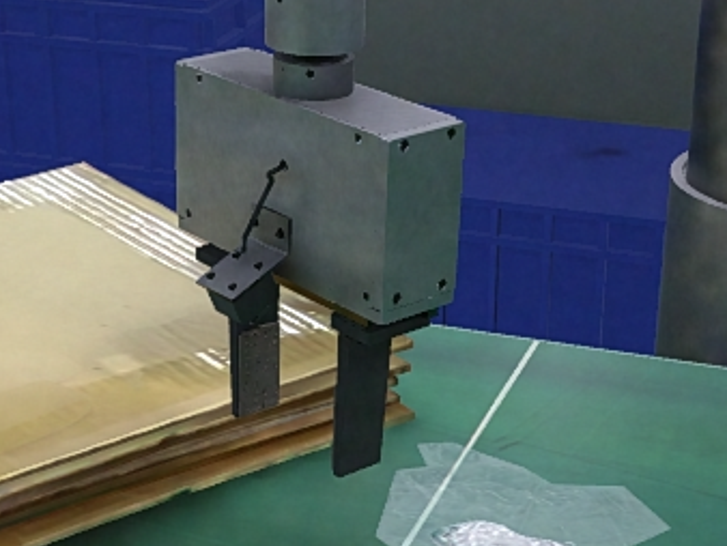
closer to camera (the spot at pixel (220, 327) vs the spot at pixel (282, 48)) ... spot at pixel (282, 48)
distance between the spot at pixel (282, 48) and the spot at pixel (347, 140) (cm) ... 5
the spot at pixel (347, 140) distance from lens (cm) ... 75
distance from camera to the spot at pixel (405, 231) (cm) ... 75
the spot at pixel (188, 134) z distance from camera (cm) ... 84
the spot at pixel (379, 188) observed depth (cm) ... 74
